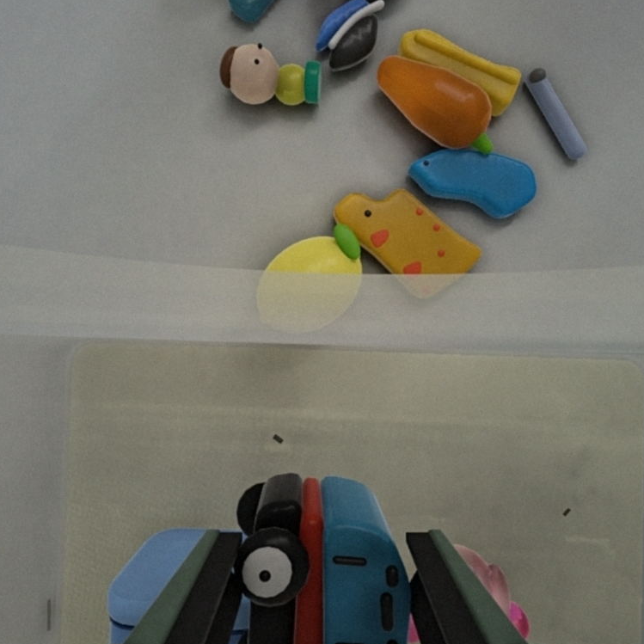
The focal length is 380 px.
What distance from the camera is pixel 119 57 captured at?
221 millimetres

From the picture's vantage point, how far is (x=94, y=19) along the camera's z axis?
0.221 metres

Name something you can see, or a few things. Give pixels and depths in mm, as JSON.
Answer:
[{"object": "orange toy carrot", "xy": [414, 84], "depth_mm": 193}, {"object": "small blue-grey tube", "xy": [567, 132], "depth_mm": 209}]

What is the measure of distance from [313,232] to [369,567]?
165mm

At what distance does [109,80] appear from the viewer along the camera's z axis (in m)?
0.221

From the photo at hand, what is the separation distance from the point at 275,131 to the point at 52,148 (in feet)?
0.434

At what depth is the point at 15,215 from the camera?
221 mm

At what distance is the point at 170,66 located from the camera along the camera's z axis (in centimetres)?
22.0

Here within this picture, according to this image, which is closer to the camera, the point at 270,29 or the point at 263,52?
the point at 263,52

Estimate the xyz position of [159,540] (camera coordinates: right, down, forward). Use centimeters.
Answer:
(-8.6, 11.5, 19.9)

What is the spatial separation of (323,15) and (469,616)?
0.283 m

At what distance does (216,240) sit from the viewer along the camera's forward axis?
0.719 ft

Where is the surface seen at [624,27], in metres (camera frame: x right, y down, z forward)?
(0.176, -0.172, 0.217)

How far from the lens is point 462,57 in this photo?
201 mm

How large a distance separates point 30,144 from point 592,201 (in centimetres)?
33.0

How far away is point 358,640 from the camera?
11.6 centimetres

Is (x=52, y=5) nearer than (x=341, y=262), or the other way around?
(x=341, y=262)
